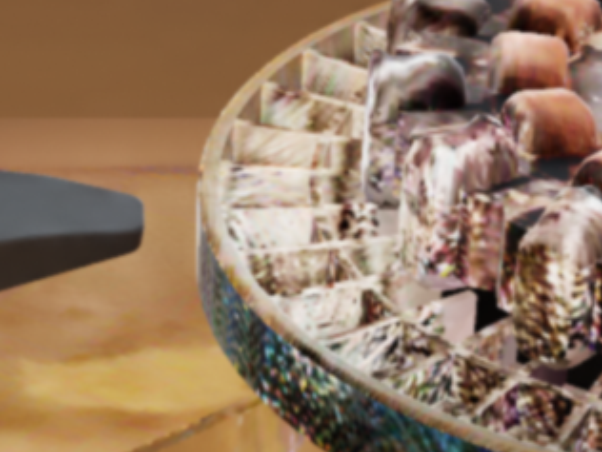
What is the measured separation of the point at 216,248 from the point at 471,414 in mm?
56

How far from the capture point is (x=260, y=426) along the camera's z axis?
2.666 ft

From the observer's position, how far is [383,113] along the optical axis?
0.70 meters

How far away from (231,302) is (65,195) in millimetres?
38

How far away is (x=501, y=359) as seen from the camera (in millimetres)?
685

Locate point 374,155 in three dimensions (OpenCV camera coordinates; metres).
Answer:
(0.011, -0.010, 0.702)

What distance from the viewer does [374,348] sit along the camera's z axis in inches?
26.86

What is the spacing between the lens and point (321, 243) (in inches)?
27.59

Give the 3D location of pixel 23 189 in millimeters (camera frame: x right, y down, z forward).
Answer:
(-41, -5, 717)

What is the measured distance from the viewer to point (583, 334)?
26.26 inches

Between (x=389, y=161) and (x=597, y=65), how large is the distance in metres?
0.04

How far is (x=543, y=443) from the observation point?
0.67m

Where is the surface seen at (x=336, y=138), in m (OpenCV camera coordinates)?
(0.005, -0.013, 0.729)

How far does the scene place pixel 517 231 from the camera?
2.199ft

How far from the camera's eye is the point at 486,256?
68.0 centimetres
